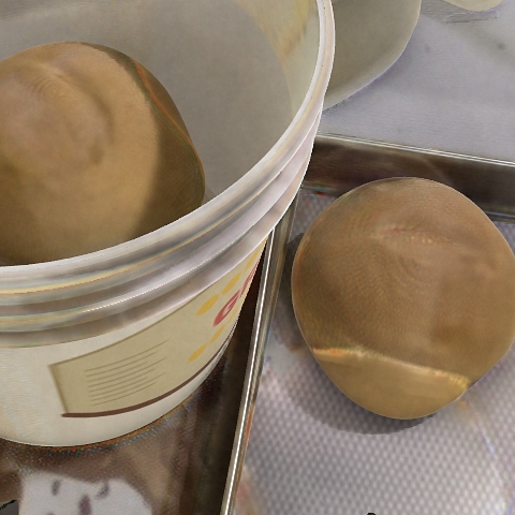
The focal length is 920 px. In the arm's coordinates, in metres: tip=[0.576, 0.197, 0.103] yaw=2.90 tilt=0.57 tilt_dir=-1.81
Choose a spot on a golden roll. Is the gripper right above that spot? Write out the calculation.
Golden roll: pixel (412, 248)
Where the gripper would land: below the picture
Error right in the picture: about 0.097 m
Error up in the picture: about 0.150 m
Picture right, in the arm's axes = (cos(yaw), sin(yaw)) = (cos(2.90), sin(2.90)) = (-0.971, 0.239)
Picture up, in the arm's axes = (-sin(yaw), cos(yaw)) = (-0.239, -0.971)
Move = error right * picture right + error up * picture up = 0.097 * (-0.971, 0.239) + 0.150 * (-0.239, -0.971) = (-0.130, -0.122) m
Target = tip + move = (0.576, 0.197) + (-0.130, -0.122) = (0.446, 0.075) m
Distance to move = sqrt((-0.130)^2 + (-0.122)^2) = 0.178 m
Lined up (within 0.02 m)? 0.178 >= 0.02, so no
